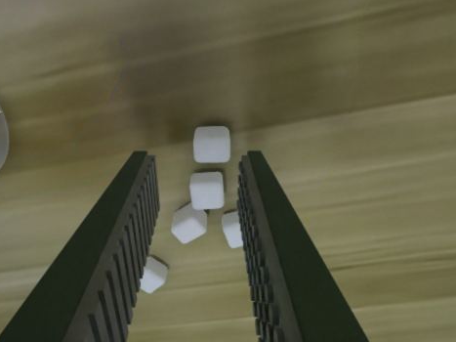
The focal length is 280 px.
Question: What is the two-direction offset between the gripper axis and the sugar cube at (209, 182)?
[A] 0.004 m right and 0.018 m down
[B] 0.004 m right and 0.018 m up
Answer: A

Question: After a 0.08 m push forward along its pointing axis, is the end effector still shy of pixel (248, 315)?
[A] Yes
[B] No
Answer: B

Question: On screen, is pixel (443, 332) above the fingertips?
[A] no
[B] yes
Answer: A

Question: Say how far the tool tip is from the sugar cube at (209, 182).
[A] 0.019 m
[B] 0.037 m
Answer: B

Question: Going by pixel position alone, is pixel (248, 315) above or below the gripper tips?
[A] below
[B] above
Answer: A

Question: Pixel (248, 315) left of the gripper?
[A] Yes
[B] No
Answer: B

